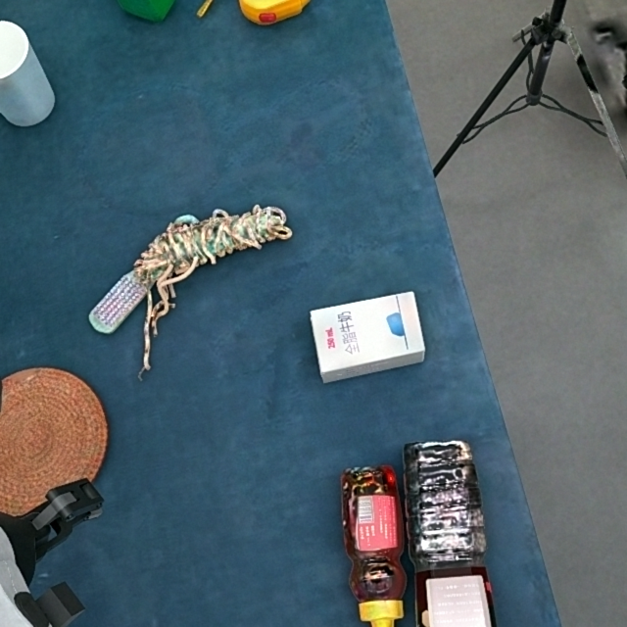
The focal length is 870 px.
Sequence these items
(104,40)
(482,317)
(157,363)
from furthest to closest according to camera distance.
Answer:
(482,317), (104,40), (157,363)

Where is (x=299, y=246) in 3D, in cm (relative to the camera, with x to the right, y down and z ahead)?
(-1.6, -7.4, 95.8)

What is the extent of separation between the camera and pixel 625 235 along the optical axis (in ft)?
5.574

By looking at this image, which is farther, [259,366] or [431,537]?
[259,366]

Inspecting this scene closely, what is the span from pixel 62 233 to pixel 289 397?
0.325 meters

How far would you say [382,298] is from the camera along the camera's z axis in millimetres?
887

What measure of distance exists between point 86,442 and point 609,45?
57.69 inches

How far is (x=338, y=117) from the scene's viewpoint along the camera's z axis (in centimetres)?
101.1

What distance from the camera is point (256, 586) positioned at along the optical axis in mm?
837

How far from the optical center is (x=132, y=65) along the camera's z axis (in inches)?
41.69

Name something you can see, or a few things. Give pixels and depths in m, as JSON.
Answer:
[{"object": "light green brush", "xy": [106, 312], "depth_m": 0.936}, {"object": "soy sauce bottle", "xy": [443, 537], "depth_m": 0.773}, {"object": "dark red squeeze bottle", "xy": [377, 525], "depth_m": 0.795}]

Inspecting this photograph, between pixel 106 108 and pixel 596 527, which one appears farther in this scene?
pixel 596 527

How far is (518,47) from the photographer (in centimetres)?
186.7

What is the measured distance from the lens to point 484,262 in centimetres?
170.3

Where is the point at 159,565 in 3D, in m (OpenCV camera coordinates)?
(-0.150, 0.246, 0.851)

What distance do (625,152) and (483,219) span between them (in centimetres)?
32.4

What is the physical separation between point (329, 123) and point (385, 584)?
51.7cm

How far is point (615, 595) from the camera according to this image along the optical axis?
4.839 ft
